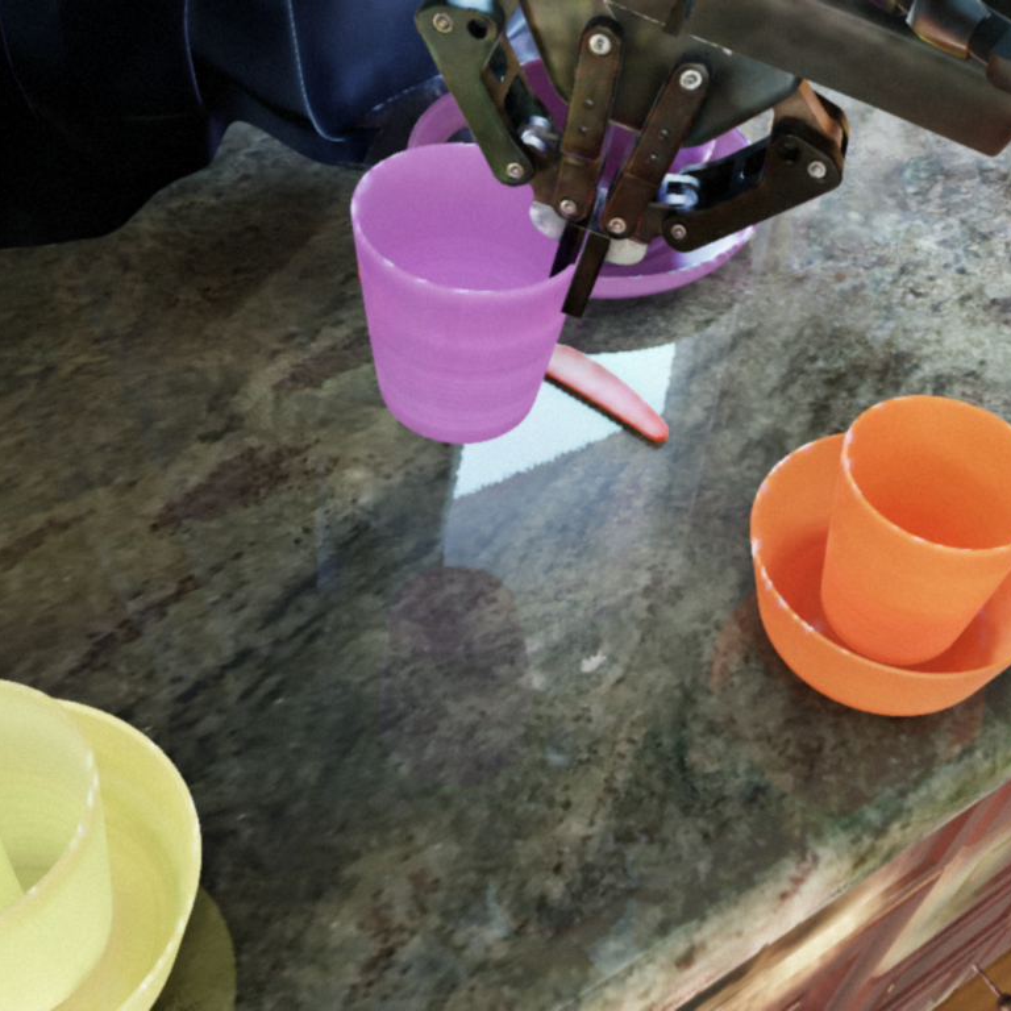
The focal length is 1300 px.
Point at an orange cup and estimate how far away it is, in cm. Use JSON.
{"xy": [945, 531], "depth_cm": 52.1}
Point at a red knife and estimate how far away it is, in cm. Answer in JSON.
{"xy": [574, 363], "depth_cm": 59.5}
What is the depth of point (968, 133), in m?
0.263
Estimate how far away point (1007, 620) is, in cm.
51.2
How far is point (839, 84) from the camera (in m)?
0.262
